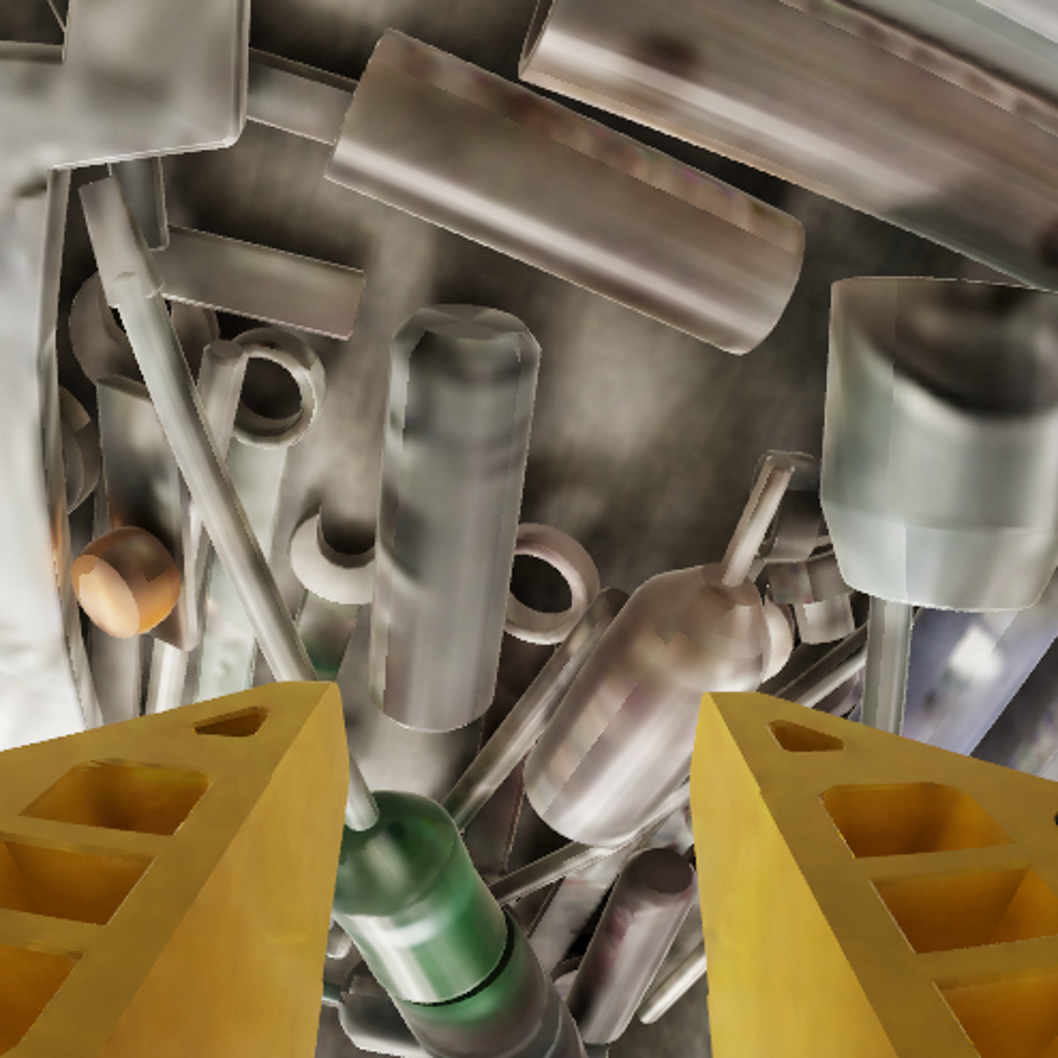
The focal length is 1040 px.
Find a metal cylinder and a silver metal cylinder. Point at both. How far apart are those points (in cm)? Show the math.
Metal cylinder: pixel (393, 121), depth ≈ 11.6 cm
Silver metal cylinder: pixel (941, 467), depth ≈ 11.7 cm
Difference in the image plane ≈ 7.6 cm
Depth difference = 11.7 - 11.6 = 0.1 cm
Distance = sqrt(difference in the image plane^2 + depth difference^2) = sqrt(7.6^2 + 0.1^2) = 7.6 cm
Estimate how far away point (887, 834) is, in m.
0.073
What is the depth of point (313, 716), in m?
0.083
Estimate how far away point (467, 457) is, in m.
0.137
